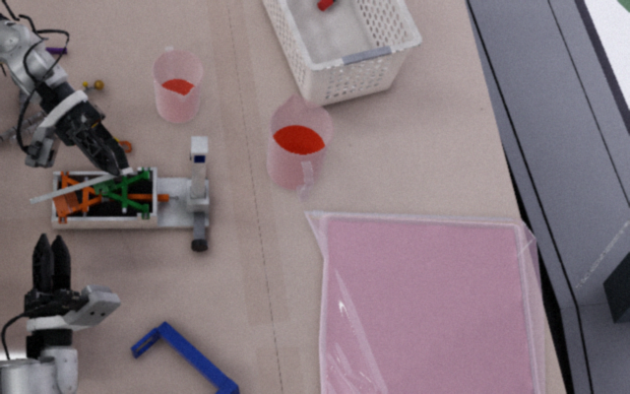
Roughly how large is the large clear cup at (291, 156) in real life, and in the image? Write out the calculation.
Actual size ≈ 13.9 cm
Opposite edges: (281, 187), (310, 101)
Apparent size = √((310 − 281)² + (187 − 101)²) = 91 px
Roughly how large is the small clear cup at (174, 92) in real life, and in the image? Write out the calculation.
Actual size ≈ 11.4 cm
Opposite edges: (170, 121), (181, 49)
Apparent size = √((181 − 170)² + (121 − 49)²) = 73 px
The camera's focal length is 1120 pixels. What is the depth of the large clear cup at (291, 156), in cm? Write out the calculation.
Depth = focal length × actual size ÷ apparent size = 1120 × 13.9 ÷ 91 = 171.1 cm
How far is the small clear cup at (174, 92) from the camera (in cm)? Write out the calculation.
Depth = focal length × actual size ÷ apparent size = 1120 × 11.4 ÷ 73 = 174.9 cm
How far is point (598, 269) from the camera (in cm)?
204.5
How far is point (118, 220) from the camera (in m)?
1.59
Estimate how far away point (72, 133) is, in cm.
147.2
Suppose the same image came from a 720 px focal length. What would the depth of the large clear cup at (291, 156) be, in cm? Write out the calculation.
Depth = focal length × actual size ÷ apparent size = 720 × 13.9 ÷ 91 = 110.0 cm
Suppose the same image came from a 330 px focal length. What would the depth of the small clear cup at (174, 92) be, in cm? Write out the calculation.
Depth = focal length × actual size ÷ apparent size = 330 × 11.4 ÷ 73 = 51.5 cm
